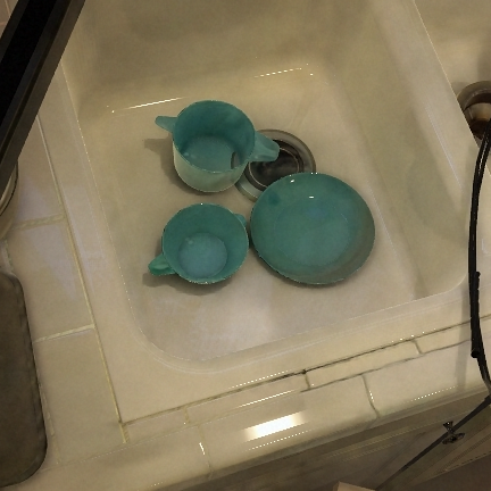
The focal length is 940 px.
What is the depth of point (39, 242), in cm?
86.4
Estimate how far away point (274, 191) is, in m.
1.15
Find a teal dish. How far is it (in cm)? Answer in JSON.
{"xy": [338, 233], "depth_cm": 114.6}
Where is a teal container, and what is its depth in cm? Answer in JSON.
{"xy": [210, 238], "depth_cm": 111.1}
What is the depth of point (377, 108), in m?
1.13
